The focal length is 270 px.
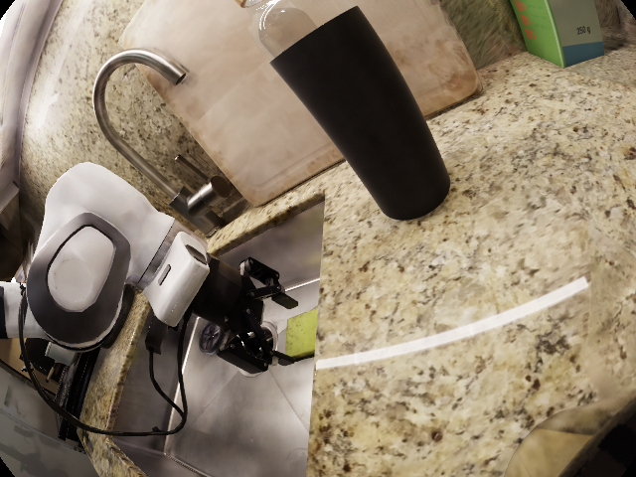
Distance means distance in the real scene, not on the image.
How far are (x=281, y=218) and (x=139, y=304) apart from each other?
0.496 m

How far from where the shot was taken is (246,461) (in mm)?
301

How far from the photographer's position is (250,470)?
0.286 metres

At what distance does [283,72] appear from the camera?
14.1 centimetres

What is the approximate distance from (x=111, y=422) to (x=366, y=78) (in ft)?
2.275

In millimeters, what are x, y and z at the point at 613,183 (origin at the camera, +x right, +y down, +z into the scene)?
(213, -40, 102)

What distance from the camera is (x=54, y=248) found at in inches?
5.15

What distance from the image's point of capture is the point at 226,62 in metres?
0.273

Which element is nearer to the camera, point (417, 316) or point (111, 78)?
point (417, 316)

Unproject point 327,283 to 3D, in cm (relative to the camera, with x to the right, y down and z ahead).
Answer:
(0.8, 3.9, 22.8)

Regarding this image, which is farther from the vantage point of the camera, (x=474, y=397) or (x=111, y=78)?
(x=111, y=78)

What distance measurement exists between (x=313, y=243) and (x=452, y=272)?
0.267m

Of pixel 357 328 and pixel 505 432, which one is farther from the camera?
pixel 357 328

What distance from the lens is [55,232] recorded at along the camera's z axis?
0.478 ft

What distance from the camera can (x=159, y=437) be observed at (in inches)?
15.99

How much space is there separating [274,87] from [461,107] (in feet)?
0.758

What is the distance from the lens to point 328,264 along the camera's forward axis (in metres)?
0.242
